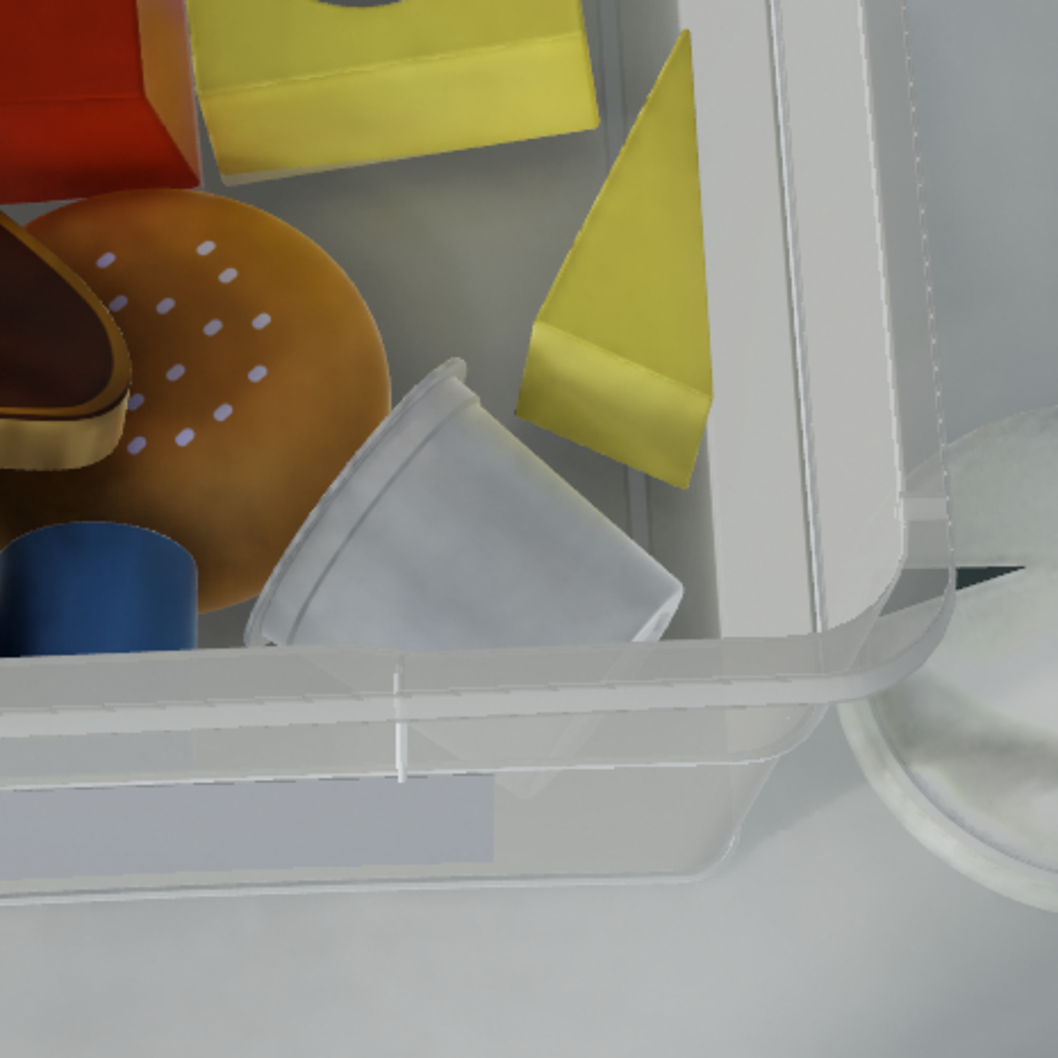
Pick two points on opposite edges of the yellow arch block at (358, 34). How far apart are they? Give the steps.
Physical size ≈ 5.7 cm
Opposite edges: (193, 61), (580, 0)
Apparent size = sqrt((580 - 193)^2 + (61 - 0)^2) = 392 px
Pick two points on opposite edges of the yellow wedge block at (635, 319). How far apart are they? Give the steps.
Physical size ≈ 5.2 cm
Opposite edges: (597, 452), (696, 107)
Apparent size = sqrt((696 - 597)^2 + (452 - 107)^2) = 359 px
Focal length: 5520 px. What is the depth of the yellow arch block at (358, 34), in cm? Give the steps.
Depth = focal length * physical size / apparent size = 5520 * 5.7 / 392 = 80.3 cm
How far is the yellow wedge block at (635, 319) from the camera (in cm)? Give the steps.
Depth = focal length * physical size / apparent size = 5520 * 5.2 / 359 = 80.0 cm
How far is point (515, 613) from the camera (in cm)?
74.6
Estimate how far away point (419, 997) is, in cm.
76.9
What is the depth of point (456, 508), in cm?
74.9
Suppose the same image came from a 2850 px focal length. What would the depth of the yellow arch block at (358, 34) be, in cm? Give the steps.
Depth = focal length * physical size / apparent size = 2850 * 5.7 / 392 = 41.4 cm
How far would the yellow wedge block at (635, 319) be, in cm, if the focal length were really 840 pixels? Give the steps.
Depth = focal length * physical size / apparent size = 840 * 5.2 / 359 = 12.2 cm
